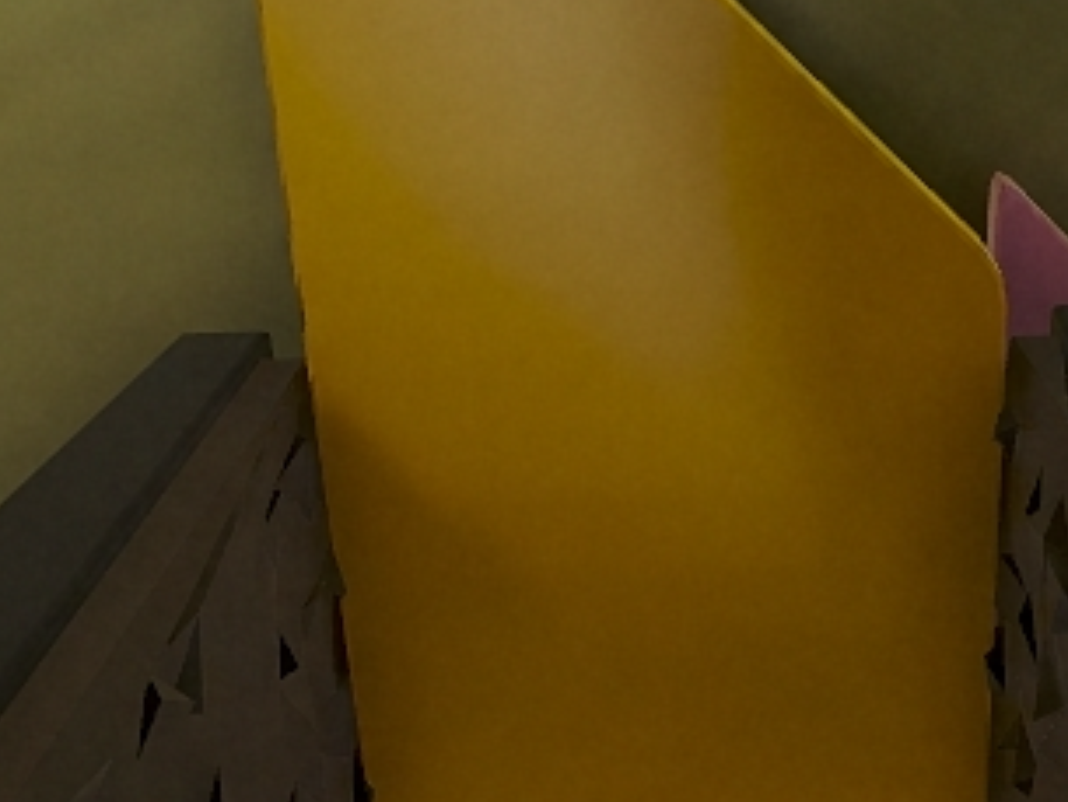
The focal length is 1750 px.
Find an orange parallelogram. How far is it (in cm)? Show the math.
Pixel: (719, 677)
Opposite edges: (332, 547), (1001, 453)
Size in pixels = sqrt((1001 - 332)^2 + (547 - 453)^2) = 676 px
Actual size ≈ 3.0 cm
Depth = focal length * actual size / size in pixels = 1750 * 3.0 / 676 = 7.8 cm
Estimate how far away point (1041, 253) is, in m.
0.086
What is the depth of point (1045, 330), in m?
0.088
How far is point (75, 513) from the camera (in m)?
0.060
